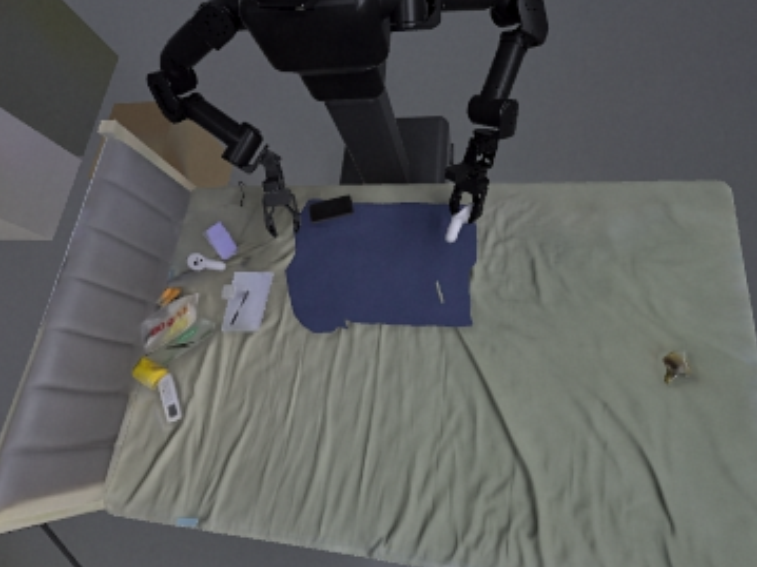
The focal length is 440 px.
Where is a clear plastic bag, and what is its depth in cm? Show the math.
Position in the image: (161, 355)
Edges: (155, 362), (212, 320)
Apparent span = sqrt((212 - 155)**2 + (362 - 320)**2) = 71 px
Actual span ~ 24.5 cm
Distance from the camera = focal length * actual span / apparent span = 440 * 24.5 / 71 = 151.8 cm
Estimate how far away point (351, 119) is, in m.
1.409
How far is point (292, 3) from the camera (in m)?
0.902
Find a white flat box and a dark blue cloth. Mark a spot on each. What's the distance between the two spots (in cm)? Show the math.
White flat box: at (251, 302), depth ~ 153.9 cm
Dark blue cloth: at (374, 243), depth ~ 153.7 cm
Gap in the image plane ~ 47.8 cm
Depth gap = 153.9 - 153.7 = 0.2 cm
Distance = sqrt(gap in the image plane**2 + depth gap**2) = sqrt(47.8**2 + 0.2**2) = 47.8 cm
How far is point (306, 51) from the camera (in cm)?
109.8
